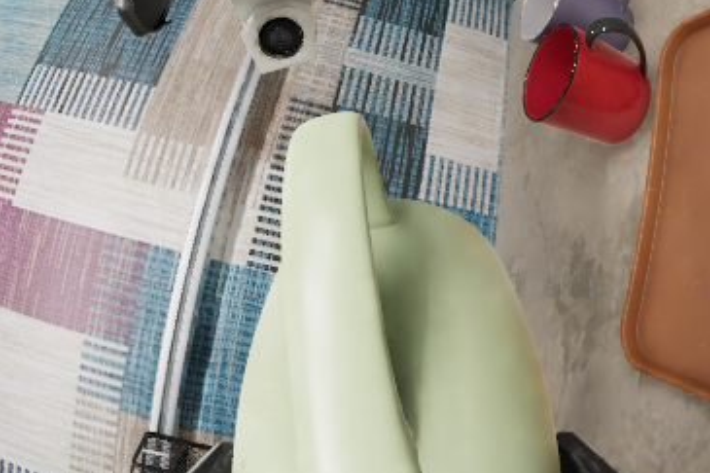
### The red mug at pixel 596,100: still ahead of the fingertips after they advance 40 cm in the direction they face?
No

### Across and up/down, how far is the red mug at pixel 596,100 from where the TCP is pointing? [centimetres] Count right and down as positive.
(16.0, -4.7)

